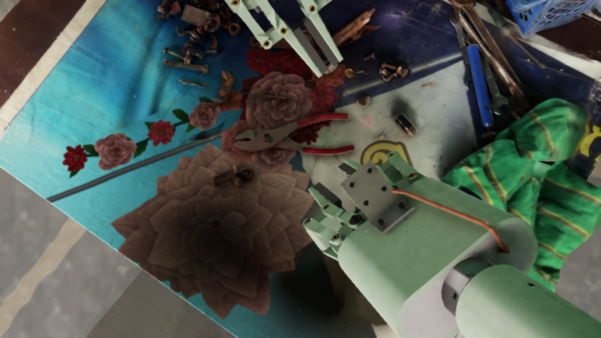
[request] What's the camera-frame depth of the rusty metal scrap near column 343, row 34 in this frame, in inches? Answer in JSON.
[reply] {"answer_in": 30.8}
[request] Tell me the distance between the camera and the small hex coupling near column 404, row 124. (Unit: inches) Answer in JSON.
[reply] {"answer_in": 29.1}
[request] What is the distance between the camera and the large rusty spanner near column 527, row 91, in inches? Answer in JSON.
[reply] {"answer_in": 28.9}
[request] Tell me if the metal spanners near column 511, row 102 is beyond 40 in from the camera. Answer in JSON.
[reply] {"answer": false}
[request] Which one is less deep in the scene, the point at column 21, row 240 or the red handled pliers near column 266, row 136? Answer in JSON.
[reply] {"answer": "red handled pliers near column 266, row 136"}
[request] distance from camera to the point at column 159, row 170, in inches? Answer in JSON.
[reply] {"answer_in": 30.3}
